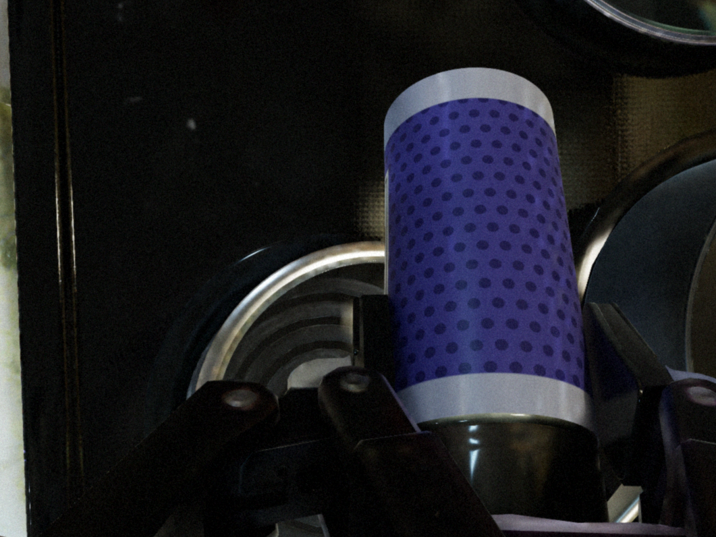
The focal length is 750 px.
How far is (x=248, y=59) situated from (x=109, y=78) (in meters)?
0.071

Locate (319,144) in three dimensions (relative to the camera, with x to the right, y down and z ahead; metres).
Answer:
(-0.020, -0.064, 0.383)

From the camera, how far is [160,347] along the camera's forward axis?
14.62 inches

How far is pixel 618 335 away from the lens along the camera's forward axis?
0.148 meters

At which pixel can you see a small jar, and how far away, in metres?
(491, 255), 0.153 metres

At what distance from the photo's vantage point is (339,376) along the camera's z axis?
0.405ft

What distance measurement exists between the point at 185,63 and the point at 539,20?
186mm

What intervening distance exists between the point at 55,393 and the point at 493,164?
0.278 meters

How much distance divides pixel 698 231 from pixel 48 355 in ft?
0.968

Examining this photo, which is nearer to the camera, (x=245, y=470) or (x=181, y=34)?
(x=245, y=470)

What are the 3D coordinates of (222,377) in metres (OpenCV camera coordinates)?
(-0.063, 0.051, 0.346)

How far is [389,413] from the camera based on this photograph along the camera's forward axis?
11.3 centimetres

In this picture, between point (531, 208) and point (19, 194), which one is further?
point (19, 194)

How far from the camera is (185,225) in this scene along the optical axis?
1.234ft

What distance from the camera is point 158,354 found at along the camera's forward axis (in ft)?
1.217

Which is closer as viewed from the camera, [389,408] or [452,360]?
[389,408]

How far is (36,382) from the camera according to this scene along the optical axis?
362 millimetres

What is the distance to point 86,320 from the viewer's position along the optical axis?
14.57 inches
